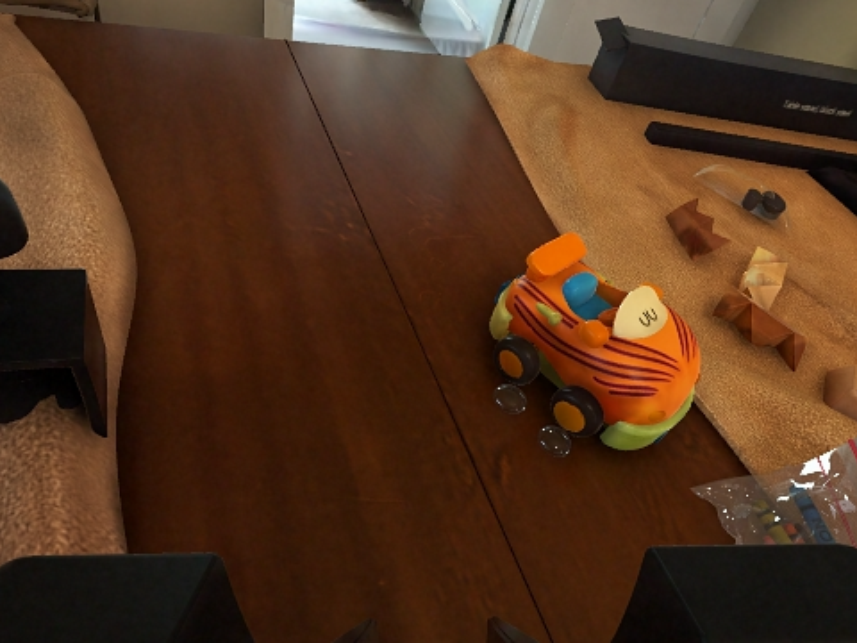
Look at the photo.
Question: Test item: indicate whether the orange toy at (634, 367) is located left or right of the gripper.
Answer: I'm going with right.

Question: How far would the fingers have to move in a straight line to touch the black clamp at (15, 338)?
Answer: Approximately 171 millimeters.

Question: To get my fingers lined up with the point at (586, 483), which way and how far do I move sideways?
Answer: Roughly 83 millimeters to the right for the point at (586, 483).

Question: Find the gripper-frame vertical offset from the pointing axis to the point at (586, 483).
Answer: The TCP, moving up or down in the gripper's own frame to center on the point at (586, 483), needs to go 58 millimeters down.

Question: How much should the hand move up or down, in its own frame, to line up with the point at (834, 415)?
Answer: The TCP, moving up or down in the end effector's frame to center on the point at (834, 415), needs to go 48 millimeters down.

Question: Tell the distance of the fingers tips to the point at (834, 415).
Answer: Estimated at 308 millimeters.

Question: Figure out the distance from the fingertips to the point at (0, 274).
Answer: About 202 millimeters straight-line.

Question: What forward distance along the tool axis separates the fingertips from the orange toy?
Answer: Approximately 147 millimeters.

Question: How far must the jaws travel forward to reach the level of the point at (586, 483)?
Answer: 135 millimeters ahead.

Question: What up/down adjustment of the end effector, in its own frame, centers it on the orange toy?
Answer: Should be 3 millimeters up.

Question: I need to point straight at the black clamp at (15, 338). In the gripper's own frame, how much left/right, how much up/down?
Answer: Aligning the claw with the black clamp at (15, 338) in gripper coordinates takes 145 millimeters to the left and 51 millimeters up.

